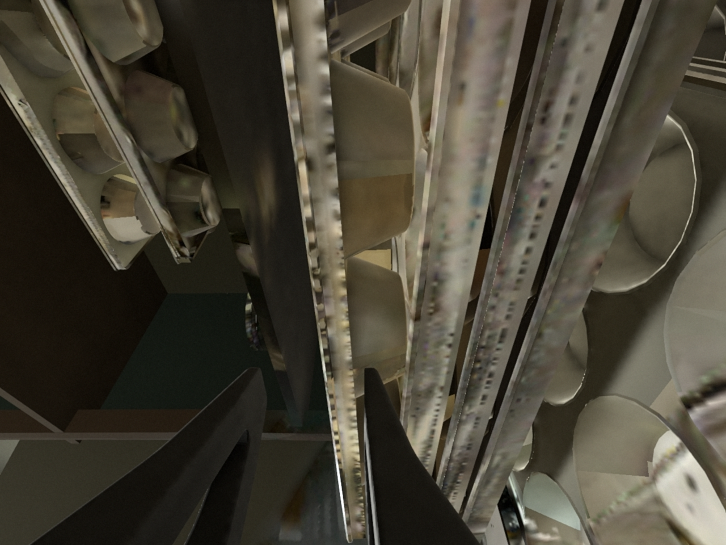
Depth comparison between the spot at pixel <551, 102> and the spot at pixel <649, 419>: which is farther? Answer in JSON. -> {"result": "spot at pixel <649, 419>"}
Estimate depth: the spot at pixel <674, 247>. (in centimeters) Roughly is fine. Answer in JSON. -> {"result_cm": 14}
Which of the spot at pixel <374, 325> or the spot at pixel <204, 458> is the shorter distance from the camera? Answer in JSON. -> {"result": "spot at pixel <204, 458>"}
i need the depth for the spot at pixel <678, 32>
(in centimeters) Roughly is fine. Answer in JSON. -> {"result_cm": 7}
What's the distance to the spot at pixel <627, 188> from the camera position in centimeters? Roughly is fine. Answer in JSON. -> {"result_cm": 9}
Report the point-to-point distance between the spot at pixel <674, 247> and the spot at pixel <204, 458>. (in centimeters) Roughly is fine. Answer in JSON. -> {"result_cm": 18}
